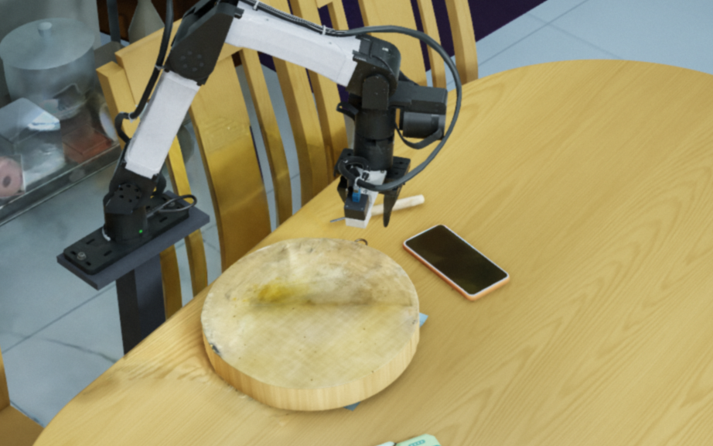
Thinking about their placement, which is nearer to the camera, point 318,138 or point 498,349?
point 498,349

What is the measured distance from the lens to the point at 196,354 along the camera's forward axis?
8.361 ft

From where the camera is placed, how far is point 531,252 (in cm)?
272.1

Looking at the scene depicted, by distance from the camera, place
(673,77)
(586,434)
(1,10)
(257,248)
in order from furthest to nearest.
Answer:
(1,10) > (673,77) > (257,248) > (586,434)

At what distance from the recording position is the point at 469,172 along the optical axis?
2877 millimetres

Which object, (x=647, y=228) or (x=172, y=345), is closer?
(x=172, y=345)

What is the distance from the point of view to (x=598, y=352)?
8.355 ft

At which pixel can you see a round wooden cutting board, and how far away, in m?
(365, 309), 2.531 m

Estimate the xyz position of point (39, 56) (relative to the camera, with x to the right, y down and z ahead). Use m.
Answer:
(-0.709, -0.373, 4.044)

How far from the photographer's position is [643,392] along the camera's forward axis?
97.80 inches

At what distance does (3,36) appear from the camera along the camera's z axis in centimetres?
425.6

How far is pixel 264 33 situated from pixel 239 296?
1.250 ft

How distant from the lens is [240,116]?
120.05 inches

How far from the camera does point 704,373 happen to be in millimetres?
2512

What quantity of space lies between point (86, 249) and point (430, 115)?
569 millimetres

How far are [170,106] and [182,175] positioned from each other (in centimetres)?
45.5

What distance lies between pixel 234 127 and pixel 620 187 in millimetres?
660

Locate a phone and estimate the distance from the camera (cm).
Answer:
(475, 276), 266.2 cm

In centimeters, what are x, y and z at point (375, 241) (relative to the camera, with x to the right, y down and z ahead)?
(2.9, 2.9, 274.2)
